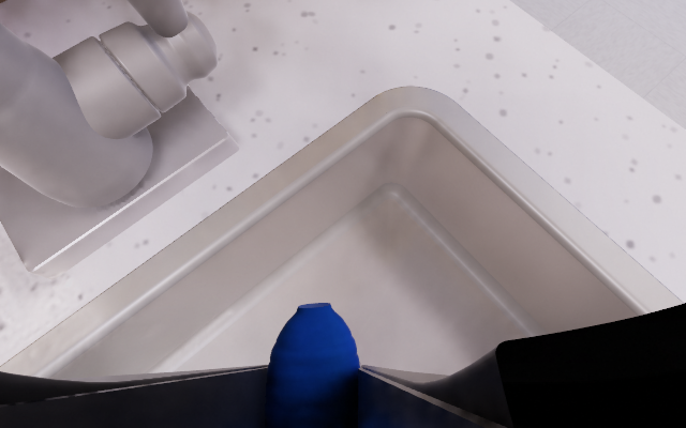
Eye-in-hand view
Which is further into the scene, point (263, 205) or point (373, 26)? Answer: Point (373, 26) is further away.
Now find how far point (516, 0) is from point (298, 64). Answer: Somewhere around 1130 mm.
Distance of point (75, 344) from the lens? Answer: Approximately 121 mm.
